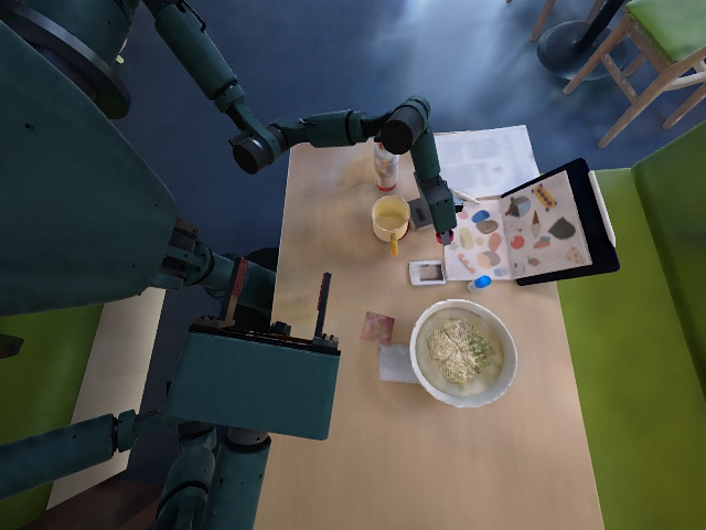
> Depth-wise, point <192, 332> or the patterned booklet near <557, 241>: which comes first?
Point <192, 332>
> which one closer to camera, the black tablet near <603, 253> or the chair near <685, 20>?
The black tablet
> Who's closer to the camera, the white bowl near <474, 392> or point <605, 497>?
The white bowl near <474, 392>
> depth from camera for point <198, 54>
Around 41.0 cm
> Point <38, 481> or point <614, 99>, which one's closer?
Point <38, 481>
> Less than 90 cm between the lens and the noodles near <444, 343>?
Yes
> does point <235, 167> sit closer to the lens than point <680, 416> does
No
